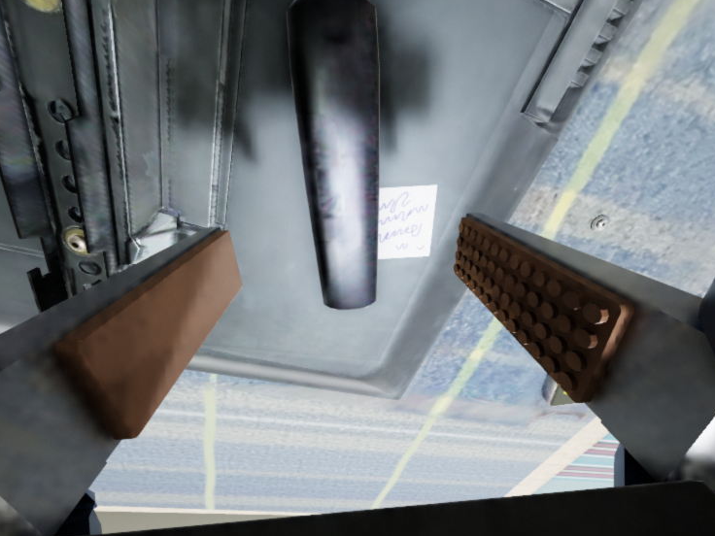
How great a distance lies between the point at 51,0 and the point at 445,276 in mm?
248

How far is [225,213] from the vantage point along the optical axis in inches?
6.75

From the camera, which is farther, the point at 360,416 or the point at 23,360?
the point at 360,416

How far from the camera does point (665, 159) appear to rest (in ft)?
0.75

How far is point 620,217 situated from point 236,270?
0.34 metres

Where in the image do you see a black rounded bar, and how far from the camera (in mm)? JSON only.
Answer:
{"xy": [330, 161], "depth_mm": 145}

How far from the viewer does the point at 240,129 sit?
15.0 centimetres

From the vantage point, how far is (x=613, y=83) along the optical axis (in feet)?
0.65

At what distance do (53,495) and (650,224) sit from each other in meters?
0.40

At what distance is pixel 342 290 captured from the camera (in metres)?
0.19

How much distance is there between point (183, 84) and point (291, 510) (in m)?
0.67

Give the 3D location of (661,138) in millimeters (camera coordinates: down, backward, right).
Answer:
(-107, -219, 249)

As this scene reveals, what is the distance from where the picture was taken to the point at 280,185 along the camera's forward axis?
0.17m

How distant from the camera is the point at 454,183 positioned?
175 mm

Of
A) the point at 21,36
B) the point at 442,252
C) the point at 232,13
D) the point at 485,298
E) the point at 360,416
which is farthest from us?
the point at 360,416

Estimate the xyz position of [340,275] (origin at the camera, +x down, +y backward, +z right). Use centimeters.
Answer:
(0.5, -18.1, -1.2)

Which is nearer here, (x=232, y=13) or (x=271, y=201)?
(x=232, y=13)

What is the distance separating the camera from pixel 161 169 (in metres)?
0.15
